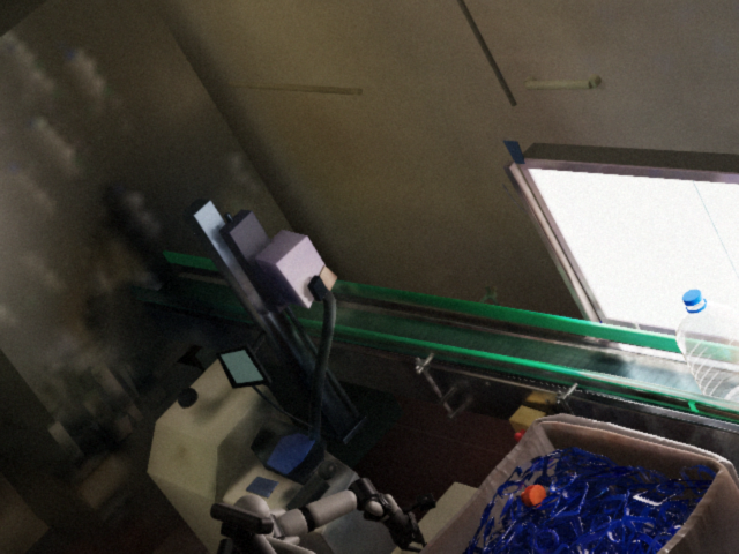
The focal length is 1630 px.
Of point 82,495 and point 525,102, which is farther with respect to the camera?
point 82,495

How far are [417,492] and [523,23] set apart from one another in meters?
1.784

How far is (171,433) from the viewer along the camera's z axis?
206.40 inches

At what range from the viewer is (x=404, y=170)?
5.663 meters

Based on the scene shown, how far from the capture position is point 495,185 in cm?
532.5

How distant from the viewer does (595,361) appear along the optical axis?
4.250 metres

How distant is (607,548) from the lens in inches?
136.38

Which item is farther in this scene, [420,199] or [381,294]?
[420,199]

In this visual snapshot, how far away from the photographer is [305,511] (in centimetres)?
386.5

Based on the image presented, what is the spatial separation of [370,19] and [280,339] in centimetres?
117.8

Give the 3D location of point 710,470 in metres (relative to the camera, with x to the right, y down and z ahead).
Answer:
(0.724, 0.410, 3.453)

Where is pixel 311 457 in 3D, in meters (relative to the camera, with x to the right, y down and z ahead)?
(-0.170, 0.526, 4.740)

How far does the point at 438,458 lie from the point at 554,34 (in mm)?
1769

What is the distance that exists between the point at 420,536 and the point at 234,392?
1.351m

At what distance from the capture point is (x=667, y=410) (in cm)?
394.6

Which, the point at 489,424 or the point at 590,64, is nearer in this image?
the point at 590,64

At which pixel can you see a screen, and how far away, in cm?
[237,367], 446.3 cm

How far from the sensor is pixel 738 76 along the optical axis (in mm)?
4174
